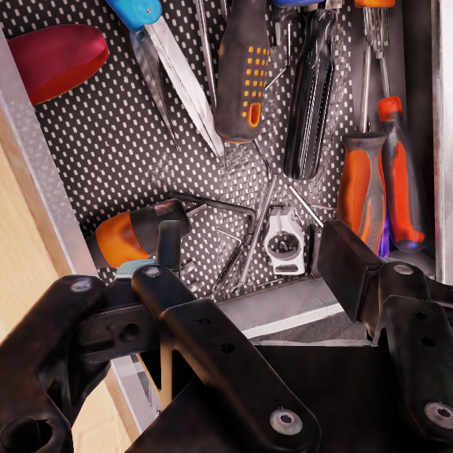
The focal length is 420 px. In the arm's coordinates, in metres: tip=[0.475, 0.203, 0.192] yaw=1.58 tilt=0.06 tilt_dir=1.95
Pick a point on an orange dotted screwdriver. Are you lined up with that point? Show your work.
Orange dotted screwdriver: pixel (234, 108)
Spot straight below the gripper: (202, 160)
Error right in the image ~ 0.015 m
Error up in the image ~ 0.040 m
Image right, in the arm's axes = (cos(yaw), sin(yaw)) = (cos(1.58), sin(1.58)) = (-0.009, 1.000)
Image up, in the arm's axes = (-sin(yaw), cos(yaw)) = (-1.000, -0.009)
Move = error right * image right + error up * image up = 0.015 * (-0.009, 1.000) + 0.040 * (-1.000, -0.009) = (-0.040, 0.015) m
Target = tip + move = (0.475, 0.203) + (-0.040, 0.015) = (0.435, 0.218) m
Distance to move = sqrt((-0.040)**2 + 0.015**2) = 0.043 m
Lined up (within 0.02 m)? 0.043 >= 0.02, so no
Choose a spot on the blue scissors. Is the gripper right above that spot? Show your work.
Blue scissors: pixel (182, 79)
Spot straight below the gripper: (202, 160)
Error right in the image ~ -0.016 m
Error up in the image ~ 0.055 m
Image right, in the arm's axes = (cos(yaw), sin(yaw)) = (cos(1.58), sin(1.58)) = (-0.009, 1.000)
Image up, in the arm's axes = (-sin(yaw), cos(yaw)) = (-1.000, -0.009)
Move = error right * image right + error up * image up = -0.016 * (-0.009, 1.000) + 0.055 * (-1.000, -0.009) = (-0.055, -0.016) m
Target = tip + move = (0.475, 0.203) + (-0.055, -0.016) = (0.420, 0.187) m
Distance to move = sqrt((-0.055)**2 + (-0.016)**2) = 0.057 m
Lined up (within 0.02 m)? 0.057 >= 0.02, so no
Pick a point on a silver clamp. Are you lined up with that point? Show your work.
Silver clamp: pixel (276, 223)
Spot straight below the gripper: (202, 160)
Error right in the image ~ 0.055 m
Error up in the image ~ -0.045 m
Image right, in the arm's axes = (cos(yaw), sin(yaw)) = (cos(1.58), sin(1.58)) = (-0.009, 1.000)
Image up, in the arm's axes = (-sin(yaw), cos(yaw)) = (-1.000, -0.009)
Move = error right * image right + error up * image up = 0.055 * (-0.009, 1.000) + (-0.045) * (-1.000, -0.009) = (0.045, 0.055) m
Target = tip + move = (0.475, 0.203) + (0.045, 0.055) = (0.520, 0.258) m
Distance to move = sqrt(0.045**2 + 0.055**2) = 0.071 m
Lined up (within 0.02 m)? 0.071 >= 0.02, so no
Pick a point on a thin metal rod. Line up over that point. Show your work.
Thin metal rod: pixel (213, 93)
Spot straight below the gripper: (202, 160)
Error right in the image ~ 0.004 m
Error up in the image ~ 0.047 m
Image right, in the arm's axes = (cos(yaw), sin(yaw)) = (cos(1.58), sin(1.58)) = (-0.009, 1.000)
Image up, in the arm's axes = (-sin(yaw), cos(yaw)) = (-1.000, -0.009)
Move = error right * image right + error up * image up = 0.004 * (-0.009, 1.000) + 0.047 * (-1.000, -0.009) = (-0.047, 0.004) m
Target = tip + move = (0.475, 0.203) + (-0.047, 0.004) = (0.428, 0.207) m
Distance to move = sqrt((-0.047)**2 + 0.004**2) = 0.047 m
Lined up to begin with (within 0.02 m)? 0.047 >= 0.02, so no
